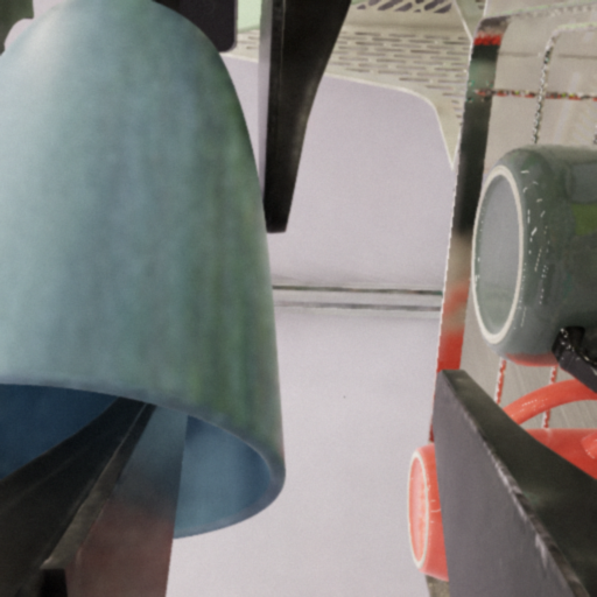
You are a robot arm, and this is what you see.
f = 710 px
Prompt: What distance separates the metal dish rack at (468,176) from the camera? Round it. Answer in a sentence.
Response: The metal dish rack at (468,176) sits about 36cm away.

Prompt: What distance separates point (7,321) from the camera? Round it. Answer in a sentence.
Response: Point (7,321) sits about 10cm away.

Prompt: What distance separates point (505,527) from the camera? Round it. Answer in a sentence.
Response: Point (505,527) sits about 9cm away.

